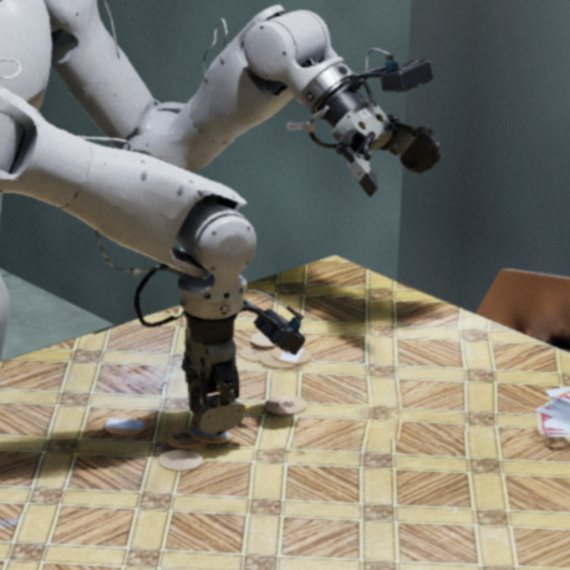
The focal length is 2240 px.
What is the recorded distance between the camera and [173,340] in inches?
118.72

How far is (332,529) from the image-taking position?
8.308ft

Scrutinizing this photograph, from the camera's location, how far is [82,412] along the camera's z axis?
2.80 metres

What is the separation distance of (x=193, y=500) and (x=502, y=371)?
0.54 m

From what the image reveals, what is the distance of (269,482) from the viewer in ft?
8.65

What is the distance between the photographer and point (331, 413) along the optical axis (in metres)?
2.81

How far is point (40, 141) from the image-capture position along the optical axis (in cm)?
247.6

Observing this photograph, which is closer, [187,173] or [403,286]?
[187,173]

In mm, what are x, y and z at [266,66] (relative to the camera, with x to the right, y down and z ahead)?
(-24, -285, 2915)

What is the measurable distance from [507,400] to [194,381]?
415mm

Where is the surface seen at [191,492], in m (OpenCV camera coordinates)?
(-0.109, 0.241, 2.611)

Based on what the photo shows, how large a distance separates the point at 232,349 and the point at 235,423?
0.10 meters

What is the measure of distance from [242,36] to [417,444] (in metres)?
0.61

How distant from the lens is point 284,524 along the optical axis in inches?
100.06

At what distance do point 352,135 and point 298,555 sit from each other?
0.64m

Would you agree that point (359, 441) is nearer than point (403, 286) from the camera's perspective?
Yes

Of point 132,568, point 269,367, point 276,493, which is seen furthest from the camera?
point 269,367

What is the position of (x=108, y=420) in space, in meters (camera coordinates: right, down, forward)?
(-0.218, 0.167, 2.779)

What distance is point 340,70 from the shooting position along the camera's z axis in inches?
114.19

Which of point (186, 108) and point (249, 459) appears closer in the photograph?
point (249, 459)

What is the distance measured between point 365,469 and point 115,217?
1.431 ft

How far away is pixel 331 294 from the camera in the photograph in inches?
124.96

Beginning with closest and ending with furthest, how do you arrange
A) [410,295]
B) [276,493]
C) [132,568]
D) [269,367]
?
[132,568]
[276,493]
[269,367]
[410,295]
